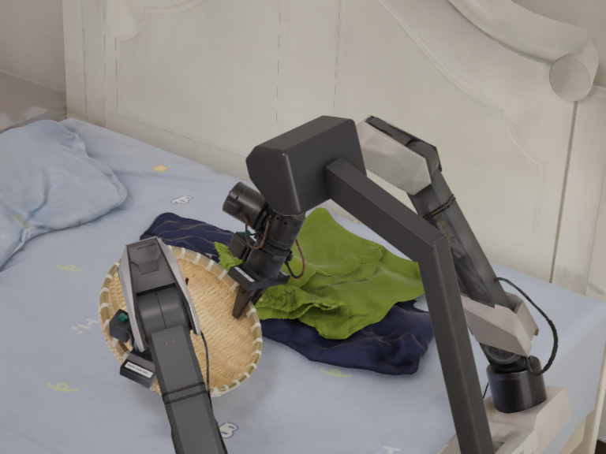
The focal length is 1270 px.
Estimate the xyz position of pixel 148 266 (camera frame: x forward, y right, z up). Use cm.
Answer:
(154.0, -18.8, -4.8)

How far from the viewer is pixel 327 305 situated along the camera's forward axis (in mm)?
2207

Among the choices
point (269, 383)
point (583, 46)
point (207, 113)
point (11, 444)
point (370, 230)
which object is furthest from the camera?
point (207, 113)

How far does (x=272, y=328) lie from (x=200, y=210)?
0.552 metres

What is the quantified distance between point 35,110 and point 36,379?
119.7 centimetres

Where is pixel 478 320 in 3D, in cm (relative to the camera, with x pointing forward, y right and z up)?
(191.3, 26.5, -14.1)

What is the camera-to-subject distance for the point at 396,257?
8.336 feet

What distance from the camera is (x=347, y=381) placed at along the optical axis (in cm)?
213.3

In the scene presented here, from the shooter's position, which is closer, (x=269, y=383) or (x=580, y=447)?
(x=269, y=383)

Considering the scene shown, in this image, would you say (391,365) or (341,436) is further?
(391,365)

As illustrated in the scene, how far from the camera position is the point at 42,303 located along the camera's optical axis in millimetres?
2333

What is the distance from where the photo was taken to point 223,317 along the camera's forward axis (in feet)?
6.893

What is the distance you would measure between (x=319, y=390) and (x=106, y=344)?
392 mm

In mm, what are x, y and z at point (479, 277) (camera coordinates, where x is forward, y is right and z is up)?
(1905, 265, -75)

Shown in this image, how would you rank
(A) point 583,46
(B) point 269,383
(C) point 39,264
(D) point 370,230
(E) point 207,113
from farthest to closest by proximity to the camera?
(E) point 207,113 → (D) point 370,230 → (C) point 39,264 → (A) point 583,46 → (B) point 269,383

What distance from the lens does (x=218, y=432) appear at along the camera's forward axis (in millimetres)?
1481

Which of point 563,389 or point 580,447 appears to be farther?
point 580,447

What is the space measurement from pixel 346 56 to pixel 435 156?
0.748 meters

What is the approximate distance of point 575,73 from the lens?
7.510ft

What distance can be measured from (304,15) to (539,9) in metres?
0.508

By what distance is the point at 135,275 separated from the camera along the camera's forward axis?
1.536m

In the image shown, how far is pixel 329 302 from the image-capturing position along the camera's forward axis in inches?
87.56

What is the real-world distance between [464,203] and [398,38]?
35.7 centimetres
